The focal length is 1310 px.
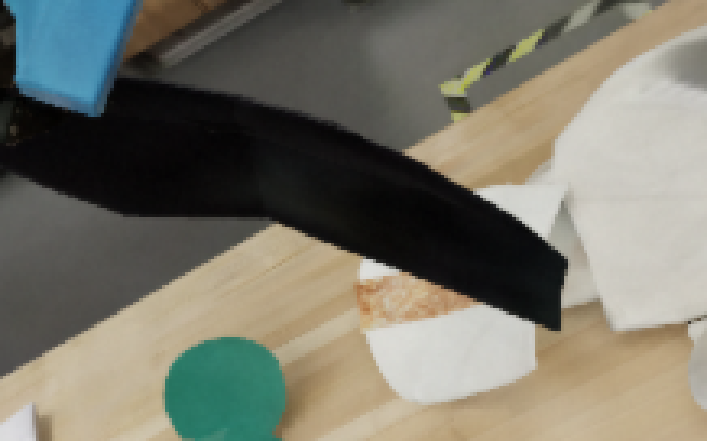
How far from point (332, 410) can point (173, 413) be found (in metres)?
0.156

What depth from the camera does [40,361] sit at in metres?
1.531

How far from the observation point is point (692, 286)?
1.095 metres

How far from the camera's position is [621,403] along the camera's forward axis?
1.095 metres

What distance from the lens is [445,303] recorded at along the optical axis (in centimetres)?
119.5

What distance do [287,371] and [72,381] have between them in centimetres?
30.2

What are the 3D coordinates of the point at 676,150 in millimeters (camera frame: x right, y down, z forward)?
(278, -61, 1144)

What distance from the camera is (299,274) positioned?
139.1 cm

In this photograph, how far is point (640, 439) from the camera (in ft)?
3.498

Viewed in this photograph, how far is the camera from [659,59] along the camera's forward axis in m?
1.204

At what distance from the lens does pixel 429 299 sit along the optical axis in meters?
1.211

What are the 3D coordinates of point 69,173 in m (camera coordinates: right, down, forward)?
(-0.187, -0.031, 0.851)

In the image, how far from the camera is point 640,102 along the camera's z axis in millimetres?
1175

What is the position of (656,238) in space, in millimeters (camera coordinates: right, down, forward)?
(256, 15, 1123)
